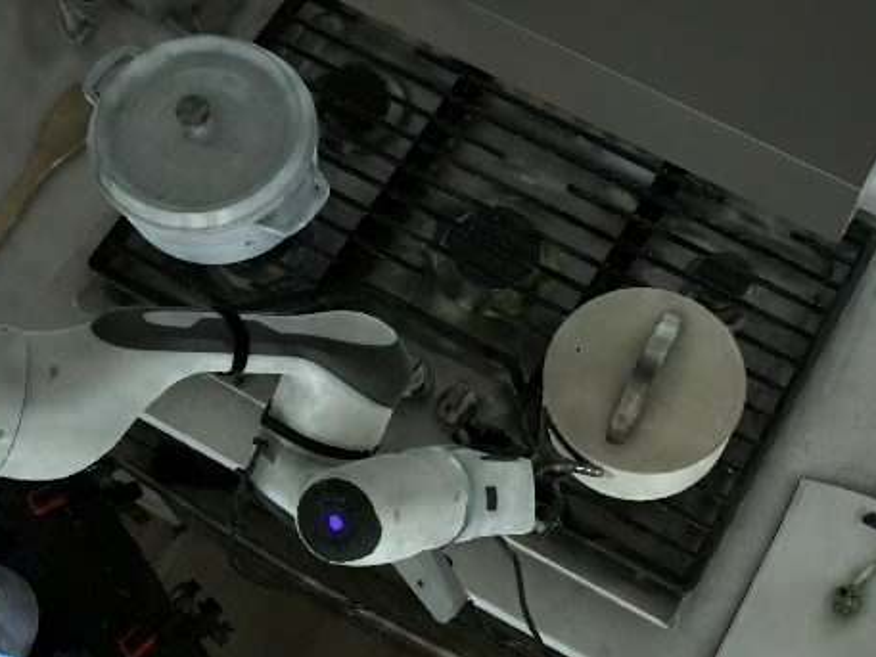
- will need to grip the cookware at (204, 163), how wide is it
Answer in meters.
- Approximately 0.24 metres.
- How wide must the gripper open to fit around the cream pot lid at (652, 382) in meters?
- Approximately 0.20 metres.
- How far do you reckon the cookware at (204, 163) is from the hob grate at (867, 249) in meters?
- Approximately 0.73 metres.
